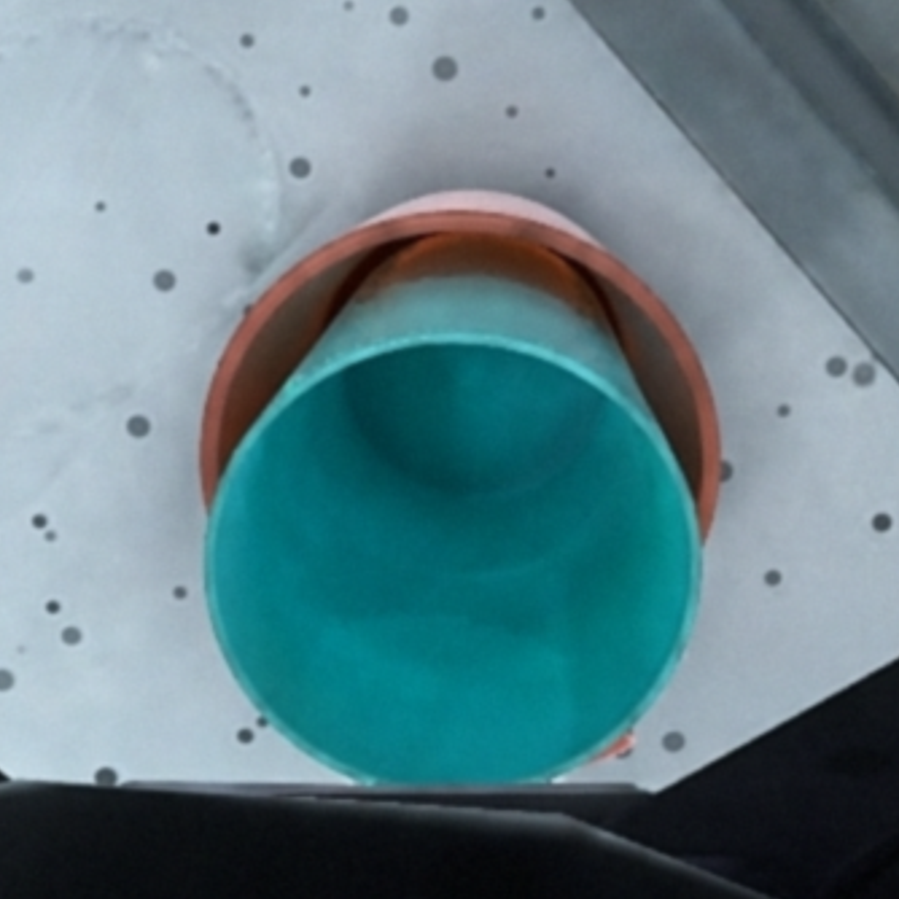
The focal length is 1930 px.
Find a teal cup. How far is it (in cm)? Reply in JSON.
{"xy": [380, 523], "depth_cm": 23.8}
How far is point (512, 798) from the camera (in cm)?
10.0
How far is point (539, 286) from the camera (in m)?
0.217
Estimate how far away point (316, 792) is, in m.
0.105
